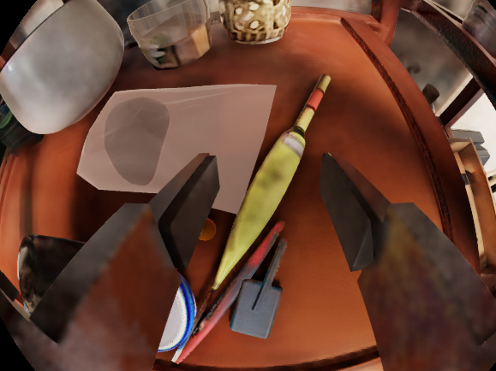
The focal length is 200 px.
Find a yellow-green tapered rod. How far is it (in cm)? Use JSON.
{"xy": [284, 152], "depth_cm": 9.4}
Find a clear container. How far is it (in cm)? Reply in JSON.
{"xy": [165, 38], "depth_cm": 10.4}
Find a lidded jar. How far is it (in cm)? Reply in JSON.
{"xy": [239, 21], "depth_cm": 11.9}
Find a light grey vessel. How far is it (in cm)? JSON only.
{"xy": [80, 64], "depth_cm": 8.3}
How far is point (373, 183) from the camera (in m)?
0.098
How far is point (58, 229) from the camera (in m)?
0.094
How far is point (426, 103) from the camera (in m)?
0.112
